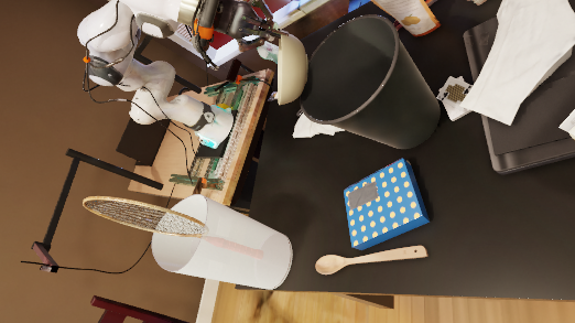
Not the length, the width: how wide is the blue box at x=403, y=210? (in inches) Reply in plain English.
The true width of the blue box at x=403, y=210 is 7.5 inches.
For the log: distance between the white cloth at x=533, y=1 and the blue box at x=403, y=210? (in inches) Reply in plain English.
Taking depth into account, the white cloth at x=533, y=1 and the blue box at x=403, y=210 are 20.5 inches apart.
What's the distance between the black bin at x=343, y=90 and the white snack pouch at x=400, y=6? (in inches) Reply in plain English.
The real-world distance between the black bin at x=343, y=90 and the white snack pouch at x=400, y=6 is approximately 11.2 inches.
